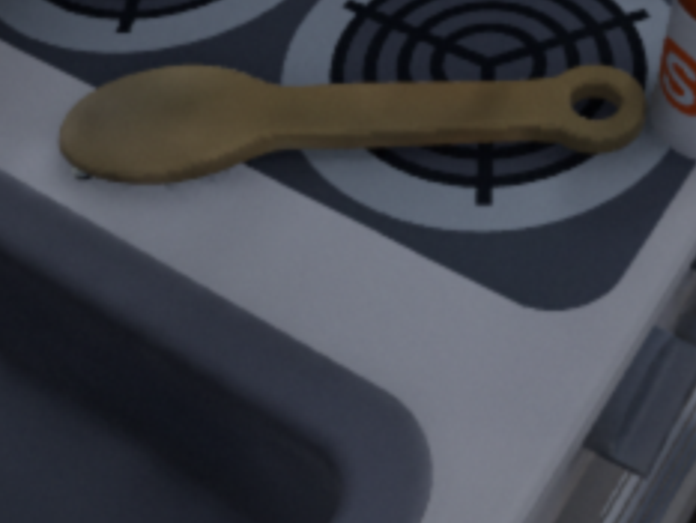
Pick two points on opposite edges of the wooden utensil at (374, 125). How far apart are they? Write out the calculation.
Real span ~ 15.7 cm
Opposite edges: (62, 125), (645, 125)
Apparent span = 645 - 62 = 583 px
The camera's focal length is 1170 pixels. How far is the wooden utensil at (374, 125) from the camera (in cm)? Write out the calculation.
Distance = focal length * real span / apparent span = 1170 * 15.7 / 583 = 31.5 cm
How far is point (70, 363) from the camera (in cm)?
32.0
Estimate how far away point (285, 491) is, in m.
0.29
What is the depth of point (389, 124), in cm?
31.0
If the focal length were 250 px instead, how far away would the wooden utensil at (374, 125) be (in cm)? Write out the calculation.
Distance = focal length * real span / apparent span = 250 * 15.7 / 583 = 6.7 cm
